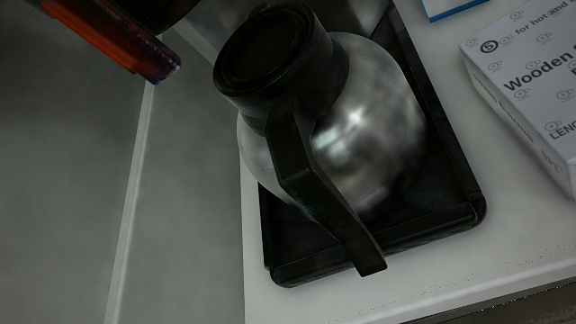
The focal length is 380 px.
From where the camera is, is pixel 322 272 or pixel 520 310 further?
pixel 520 310

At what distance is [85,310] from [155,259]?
0.225 feet

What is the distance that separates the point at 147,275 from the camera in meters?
0.32

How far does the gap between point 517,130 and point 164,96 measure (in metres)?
0.36

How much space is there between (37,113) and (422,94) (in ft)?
1.13

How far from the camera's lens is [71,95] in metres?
0.35

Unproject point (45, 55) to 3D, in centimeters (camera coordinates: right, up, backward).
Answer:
(-21.6, 9.5, -34.2)

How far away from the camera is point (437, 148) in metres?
0.36

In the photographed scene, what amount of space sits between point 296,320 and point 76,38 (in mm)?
353

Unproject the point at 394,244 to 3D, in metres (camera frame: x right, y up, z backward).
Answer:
(0.092, -0.071, -0.330)

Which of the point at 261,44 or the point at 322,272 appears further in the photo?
the point at 322,272

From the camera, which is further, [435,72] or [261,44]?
[435,72]

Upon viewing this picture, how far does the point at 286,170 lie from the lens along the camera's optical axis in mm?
234

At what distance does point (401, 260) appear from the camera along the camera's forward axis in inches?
13.45

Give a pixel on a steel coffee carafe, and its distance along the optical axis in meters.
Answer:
(355, 120), 0.283 meters

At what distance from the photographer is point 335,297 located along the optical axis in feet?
1.18

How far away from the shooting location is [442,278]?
31.6 centimetres

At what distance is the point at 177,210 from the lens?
0.38 meters
